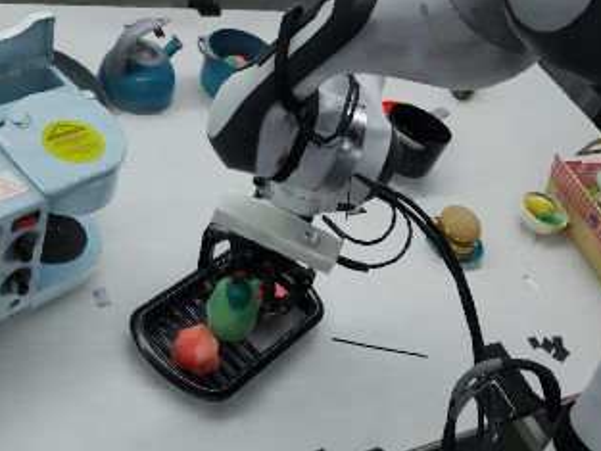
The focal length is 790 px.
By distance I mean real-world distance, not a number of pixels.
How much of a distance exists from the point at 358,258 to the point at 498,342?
0.233 m

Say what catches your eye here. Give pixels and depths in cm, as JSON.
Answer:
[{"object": "green pear", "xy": [233, 315], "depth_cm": 90.7}, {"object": "yellow toy fruit", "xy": [542, 210], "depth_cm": 131.3}, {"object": "teal kettle", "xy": [139, 85], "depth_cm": 117.9}]

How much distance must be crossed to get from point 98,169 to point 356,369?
420 mm

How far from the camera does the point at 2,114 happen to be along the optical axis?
2.728 ft

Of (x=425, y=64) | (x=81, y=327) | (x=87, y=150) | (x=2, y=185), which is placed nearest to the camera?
(x=425, y=64)

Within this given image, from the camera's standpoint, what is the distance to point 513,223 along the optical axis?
52.66 inches

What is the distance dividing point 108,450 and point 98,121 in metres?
0.350

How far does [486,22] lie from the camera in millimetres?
505

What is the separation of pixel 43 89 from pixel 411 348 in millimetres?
575

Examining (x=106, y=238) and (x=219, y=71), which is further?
(x=219, y=71)

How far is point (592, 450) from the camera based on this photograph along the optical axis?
39.9cm

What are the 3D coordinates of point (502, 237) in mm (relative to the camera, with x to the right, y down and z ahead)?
(331, 19, 1302)

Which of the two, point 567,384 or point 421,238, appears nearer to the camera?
point 567,384

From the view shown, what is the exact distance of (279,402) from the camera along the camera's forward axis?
93.6 centimetres

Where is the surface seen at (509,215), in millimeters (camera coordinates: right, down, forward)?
(356, -16, 1349)

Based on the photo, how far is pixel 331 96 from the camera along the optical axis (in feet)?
2.396

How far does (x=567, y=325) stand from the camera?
3.951ft

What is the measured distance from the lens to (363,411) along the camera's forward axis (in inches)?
38.09
